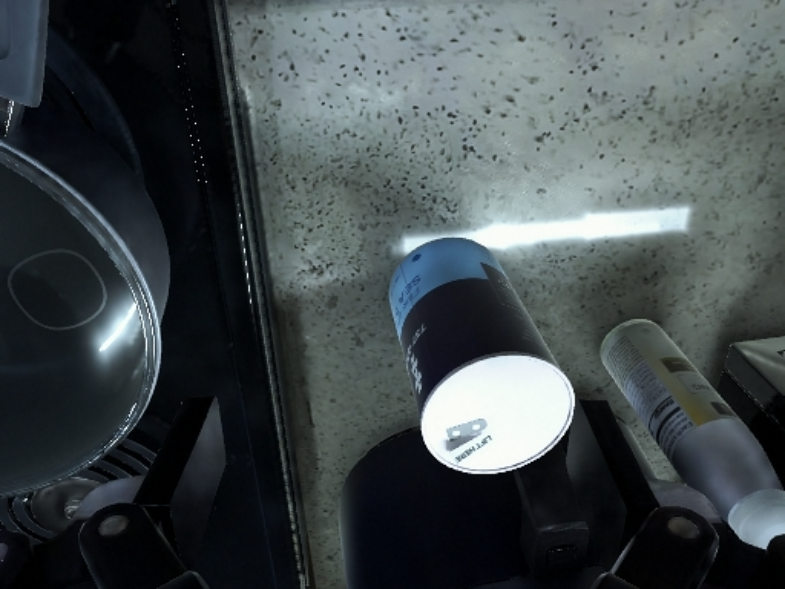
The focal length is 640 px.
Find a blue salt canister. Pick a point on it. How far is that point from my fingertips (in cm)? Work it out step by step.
Where the fingertips would meet: pixel (395, 395), depth ≈ 16.9 cm
Blue salt canister: pixel (468, 324), depth ≈ 35.8 cm
Forward = object depth − fingertip depth = 35.8 − 16.9 = 18.9 cm
Right of the fingertips ≈ 4.2 cm
Down from the fingertips ≈ -1.0 cm
Total distance = √(forward² + right² + down²) = √(18.9² + 4.2² + (-1.0)²) = 19.4 cm
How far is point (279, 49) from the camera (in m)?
0.37
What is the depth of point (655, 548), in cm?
10.7
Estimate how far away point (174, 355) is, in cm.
40.6
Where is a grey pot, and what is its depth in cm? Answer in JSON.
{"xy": [106, 171], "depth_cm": 28.9}
